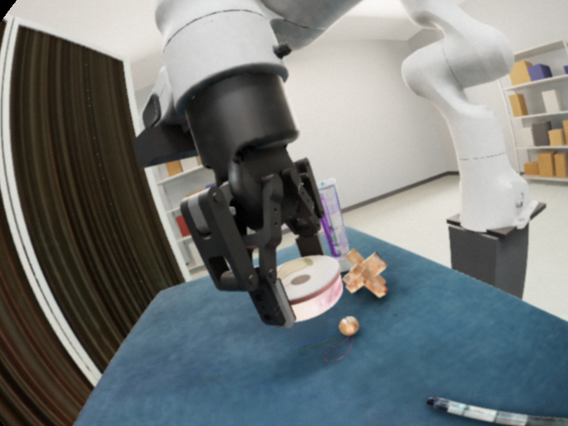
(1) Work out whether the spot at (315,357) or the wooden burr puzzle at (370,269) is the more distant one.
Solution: the wooden burr puzzle at (370,269)
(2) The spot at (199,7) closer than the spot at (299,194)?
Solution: yes
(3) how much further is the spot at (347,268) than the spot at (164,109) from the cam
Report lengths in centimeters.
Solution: 26.7cm
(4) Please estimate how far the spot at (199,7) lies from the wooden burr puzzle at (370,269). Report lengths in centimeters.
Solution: 34.6cm
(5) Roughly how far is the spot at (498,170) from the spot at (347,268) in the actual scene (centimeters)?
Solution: 34.4cm
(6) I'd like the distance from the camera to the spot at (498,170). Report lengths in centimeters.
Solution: 32.2cm
